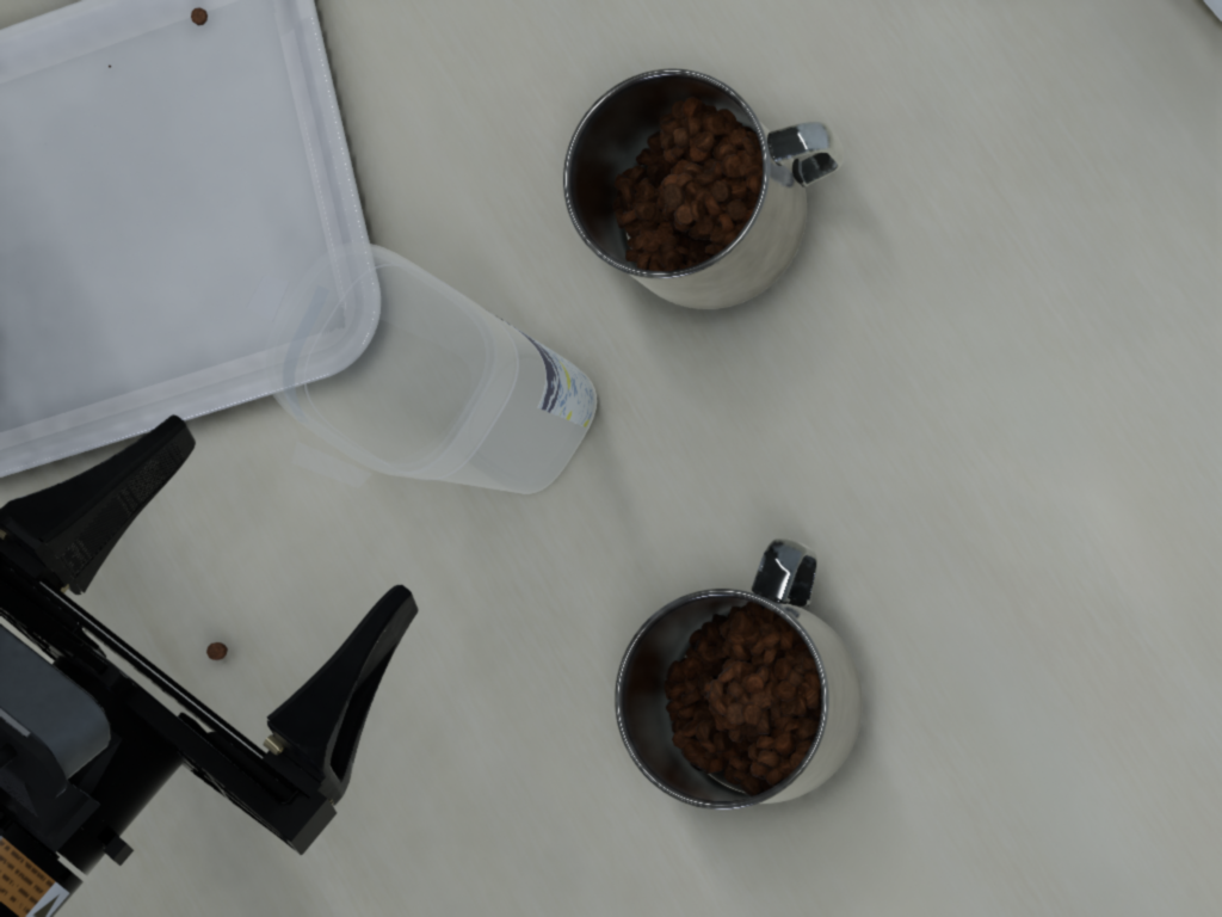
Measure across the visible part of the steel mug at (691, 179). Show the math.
Real size ≈ 8.0 cm
Opposite edges: (639, 281), (736, 92)
Size in pixels = √((736 − 639)² + (281 − 92)²) = 212 px
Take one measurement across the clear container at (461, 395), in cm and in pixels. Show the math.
Real size ≈ 6.8 cm
Opposite edges: (373, 469), (477, 303)
Size in pixels = √((477 − 373)² + (469 − 303)²) = 196 px
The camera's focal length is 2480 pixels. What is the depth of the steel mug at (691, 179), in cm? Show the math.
Distance = focal length × real size ÷ size in pixels = 2480 × 8.0 ÷ 212 = 93.6 cm
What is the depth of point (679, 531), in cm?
100.5
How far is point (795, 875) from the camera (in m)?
0.977
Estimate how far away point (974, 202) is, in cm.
98.6
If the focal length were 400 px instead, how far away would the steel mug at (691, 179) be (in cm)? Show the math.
Distance = focal length × real size ÷ size in pixels = 400 × 8.0 ÷ 212 = 15.1 cm
